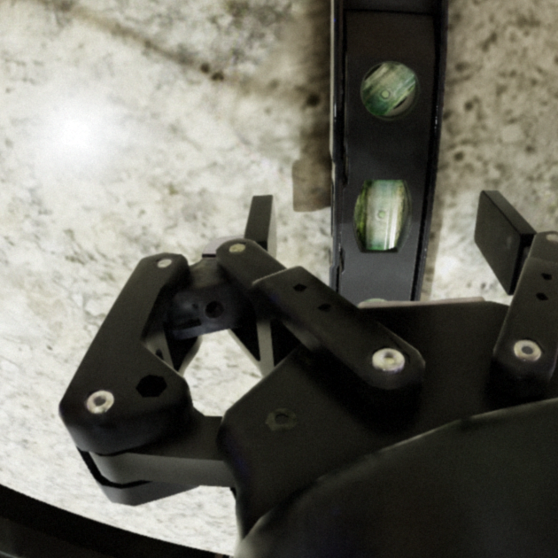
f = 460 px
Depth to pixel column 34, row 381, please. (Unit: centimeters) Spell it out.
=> Twenty-five centimetres.
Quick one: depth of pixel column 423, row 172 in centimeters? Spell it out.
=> Sixteen centimetres.
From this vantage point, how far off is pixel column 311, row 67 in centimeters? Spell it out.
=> Fifteen centimetres.
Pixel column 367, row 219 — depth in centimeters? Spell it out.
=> Seventeen centimetres.
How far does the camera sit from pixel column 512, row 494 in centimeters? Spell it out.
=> Three centimetres.
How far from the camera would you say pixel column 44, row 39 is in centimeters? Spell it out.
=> Fifteen centimetres.
